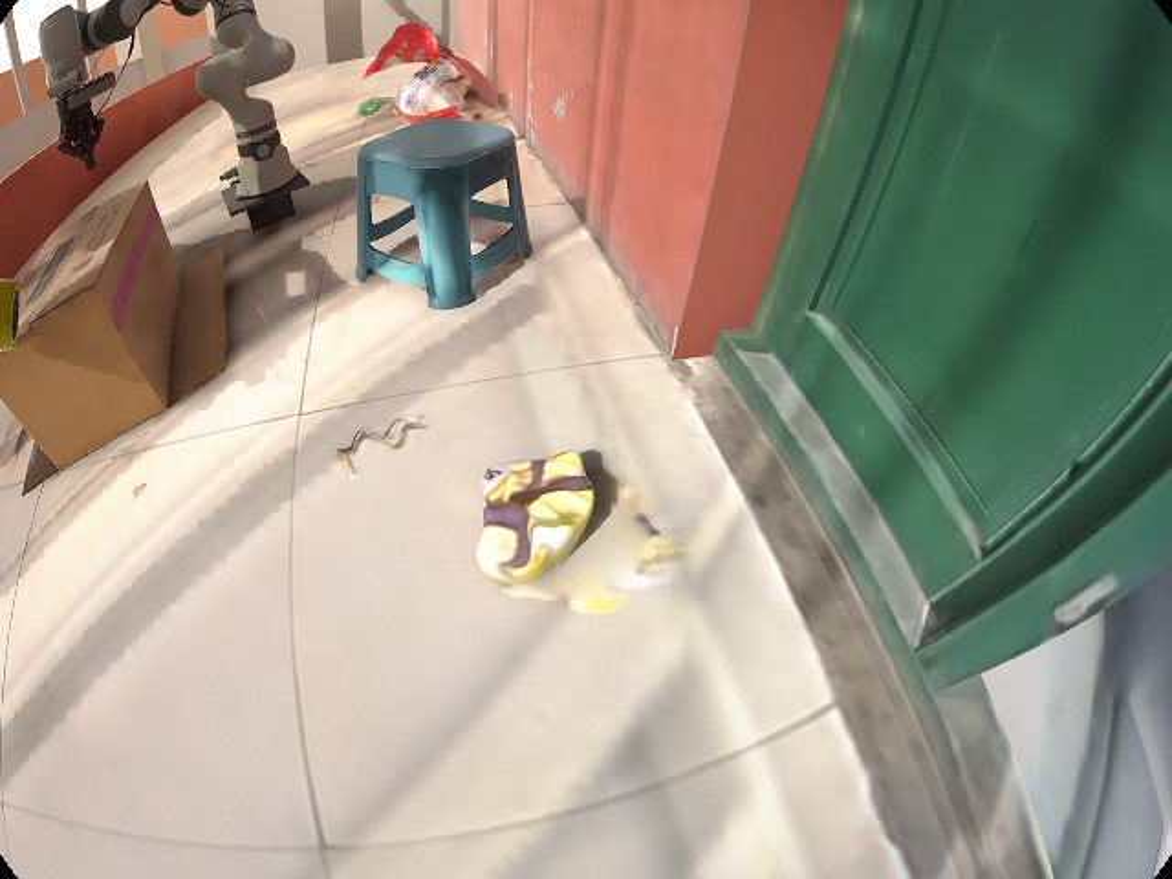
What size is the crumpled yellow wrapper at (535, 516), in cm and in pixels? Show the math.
Actual span ≈ 11.8 cm
Opposite edges: (483, 511), (587, 521)
Apparent span = √((587 - 483)² + (521 - 511)²) = 104 px
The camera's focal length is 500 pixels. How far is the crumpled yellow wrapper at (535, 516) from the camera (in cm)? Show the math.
Depth = focal length × actual span / apparent span = 500 × 11.8 / 104 = 56.7 cm
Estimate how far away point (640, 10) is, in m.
0.59
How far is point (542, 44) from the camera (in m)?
1.10
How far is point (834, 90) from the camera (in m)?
0.47
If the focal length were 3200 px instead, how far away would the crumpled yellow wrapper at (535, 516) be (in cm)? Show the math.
Depth = focal length × actual span / apparent span = 3200 × 11.8 / 104 = 363.1 cm
